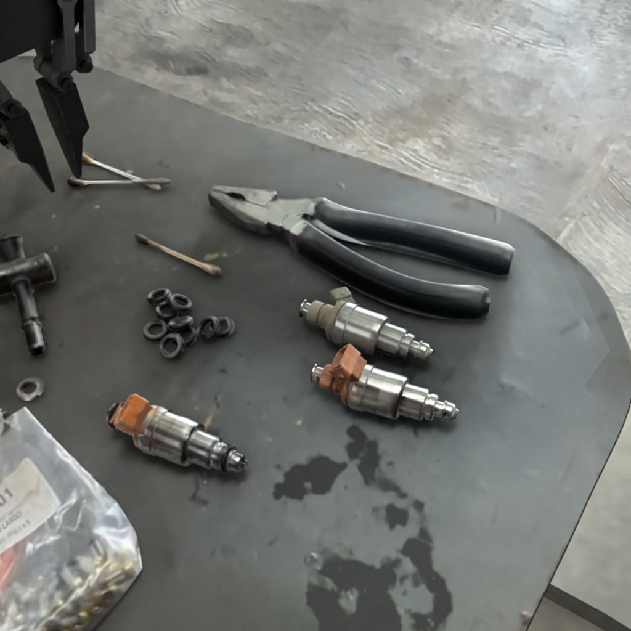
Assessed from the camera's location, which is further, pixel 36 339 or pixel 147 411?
pixel 36 339

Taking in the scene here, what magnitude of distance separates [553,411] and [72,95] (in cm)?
29.6

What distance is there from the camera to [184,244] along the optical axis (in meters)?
0.495

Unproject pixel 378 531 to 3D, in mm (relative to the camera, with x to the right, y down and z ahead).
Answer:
(29, 102, 365)

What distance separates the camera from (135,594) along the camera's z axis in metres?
0.352

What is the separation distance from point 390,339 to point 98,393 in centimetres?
16.2

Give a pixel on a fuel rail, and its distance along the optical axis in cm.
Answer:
(15, 262), 46.3 cm

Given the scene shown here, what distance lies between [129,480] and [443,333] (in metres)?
0.187

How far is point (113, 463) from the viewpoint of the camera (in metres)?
0.396

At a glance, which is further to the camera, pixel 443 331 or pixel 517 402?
pixel 443 331

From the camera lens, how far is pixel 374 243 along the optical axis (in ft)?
1.562

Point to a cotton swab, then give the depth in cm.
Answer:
(210, 270), 47.2 cm

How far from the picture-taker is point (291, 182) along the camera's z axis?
0.528m

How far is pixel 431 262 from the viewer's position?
47.4 cm

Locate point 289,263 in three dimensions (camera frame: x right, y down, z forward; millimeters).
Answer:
(-16, -32, 479)

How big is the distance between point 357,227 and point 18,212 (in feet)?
0.759

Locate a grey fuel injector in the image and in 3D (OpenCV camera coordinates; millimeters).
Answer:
(390, 342), at (40, 14, 413)

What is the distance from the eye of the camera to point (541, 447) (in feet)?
1.277

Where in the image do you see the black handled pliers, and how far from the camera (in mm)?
(304,238), 466 mm

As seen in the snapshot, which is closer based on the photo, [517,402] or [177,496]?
[177,496]

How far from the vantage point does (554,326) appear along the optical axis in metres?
0.437
